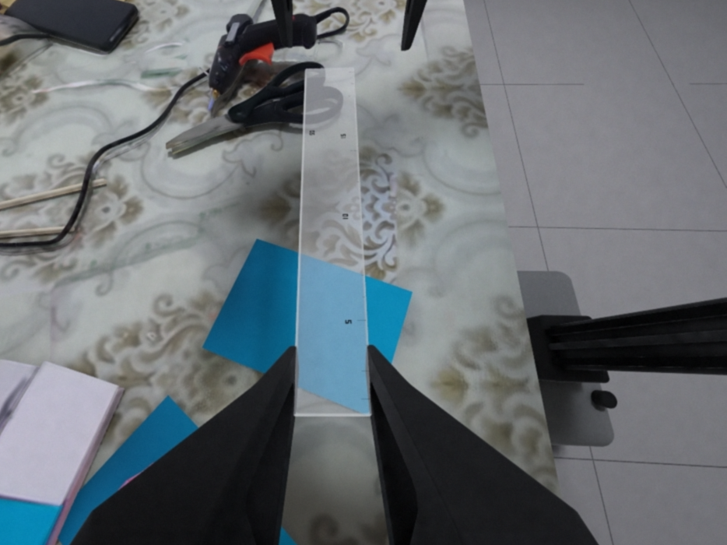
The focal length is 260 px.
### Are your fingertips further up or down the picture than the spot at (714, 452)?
up

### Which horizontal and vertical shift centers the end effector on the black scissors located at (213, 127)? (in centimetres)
left 12.6 cm, then up 10.0 cm

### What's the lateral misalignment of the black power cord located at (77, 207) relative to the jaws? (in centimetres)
left 24.6 cm

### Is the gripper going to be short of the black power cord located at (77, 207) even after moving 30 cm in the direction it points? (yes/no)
no

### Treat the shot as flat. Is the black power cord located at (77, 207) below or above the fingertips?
above

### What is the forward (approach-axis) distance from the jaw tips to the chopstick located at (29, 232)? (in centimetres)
15.6 cm

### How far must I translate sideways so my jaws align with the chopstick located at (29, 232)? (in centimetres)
left 29.1 cm

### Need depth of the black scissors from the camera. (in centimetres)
28.1 cm

